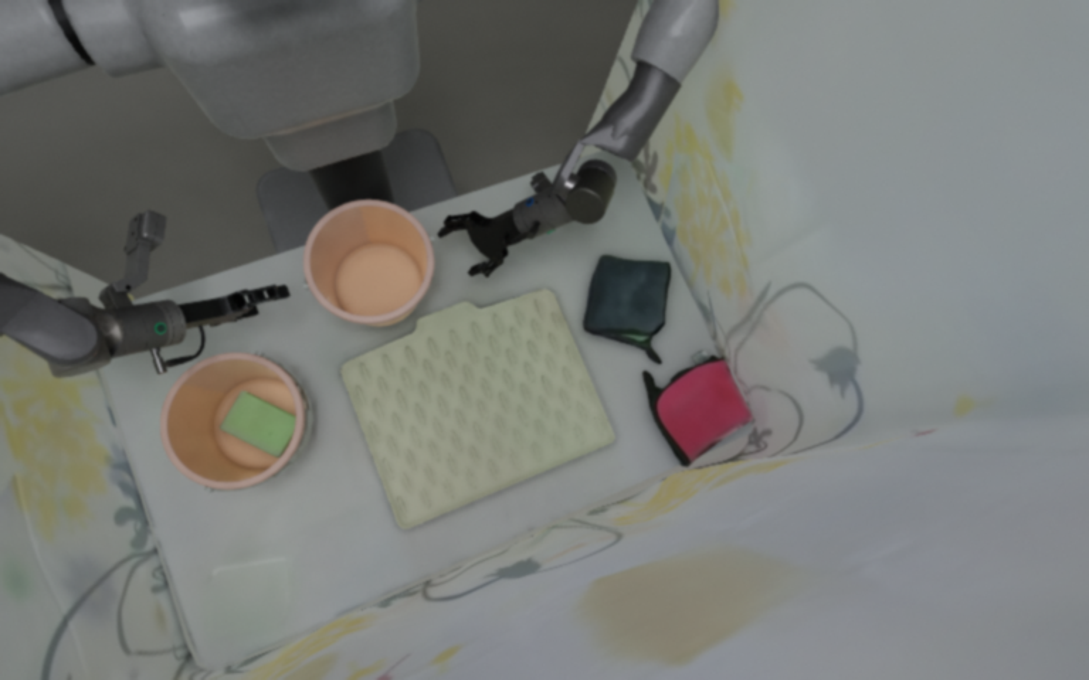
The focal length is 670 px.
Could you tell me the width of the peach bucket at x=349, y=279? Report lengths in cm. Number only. 19.4
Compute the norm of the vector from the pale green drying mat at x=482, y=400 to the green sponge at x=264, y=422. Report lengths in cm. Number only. 35.4
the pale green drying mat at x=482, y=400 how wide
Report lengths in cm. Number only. 39.4
